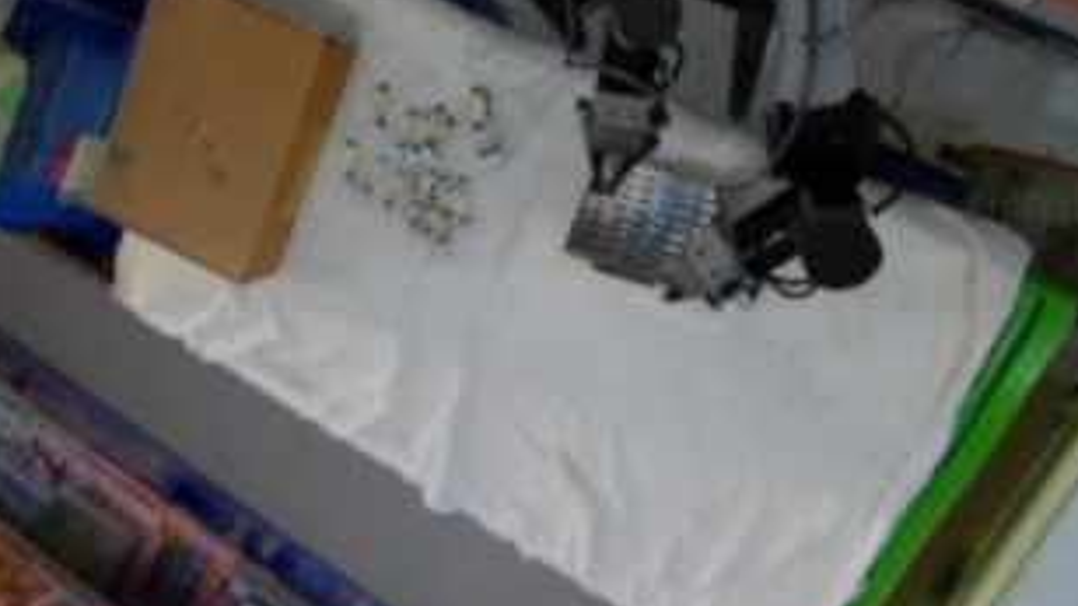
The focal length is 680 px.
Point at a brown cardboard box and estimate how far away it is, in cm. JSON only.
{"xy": [264, 103], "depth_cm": 89.1}
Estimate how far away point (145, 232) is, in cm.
95.4
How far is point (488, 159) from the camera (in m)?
0.91
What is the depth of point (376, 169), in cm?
94.9
